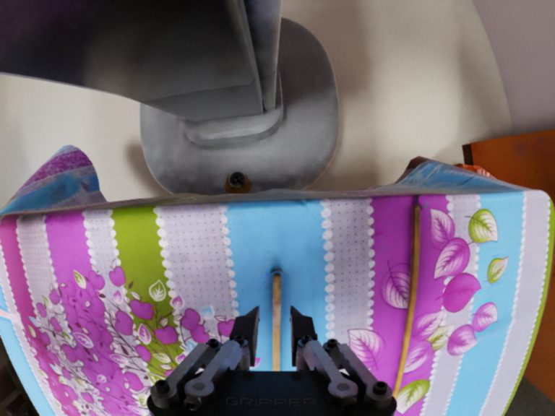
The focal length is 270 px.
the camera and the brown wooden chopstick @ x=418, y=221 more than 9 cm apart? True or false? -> true
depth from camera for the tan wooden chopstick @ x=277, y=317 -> 20.3 cm
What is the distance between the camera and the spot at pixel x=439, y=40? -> 84.8 cm
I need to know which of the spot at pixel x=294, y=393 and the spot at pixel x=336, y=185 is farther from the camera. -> the spot at pixel x=336, y=185
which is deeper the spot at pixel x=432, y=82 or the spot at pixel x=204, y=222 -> the spot at pixel x=432, y=82
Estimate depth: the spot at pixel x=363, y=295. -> 21.0 cm
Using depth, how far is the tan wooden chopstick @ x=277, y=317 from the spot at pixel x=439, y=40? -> 123.6 cm
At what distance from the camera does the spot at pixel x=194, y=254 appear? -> 20.6 cm
